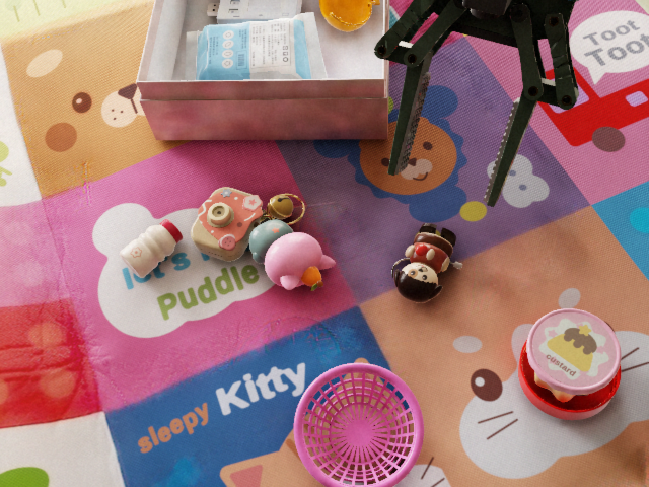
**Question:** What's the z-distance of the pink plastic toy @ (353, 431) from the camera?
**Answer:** 19.6 in

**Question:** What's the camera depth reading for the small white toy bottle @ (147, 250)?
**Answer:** 22.0 in

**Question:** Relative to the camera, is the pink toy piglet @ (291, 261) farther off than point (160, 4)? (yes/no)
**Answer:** no

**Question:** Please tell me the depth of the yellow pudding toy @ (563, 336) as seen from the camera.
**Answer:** 18.7 in

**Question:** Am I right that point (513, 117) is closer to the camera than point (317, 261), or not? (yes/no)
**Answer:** yes

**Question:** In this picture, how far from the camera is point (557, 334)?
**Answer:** 18.8 in

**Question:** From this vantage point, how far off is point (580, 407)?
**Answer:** 19.5 in

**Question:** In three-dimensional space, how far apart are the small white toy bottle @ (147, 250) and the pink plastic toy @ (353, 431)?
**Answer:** 8.0 in

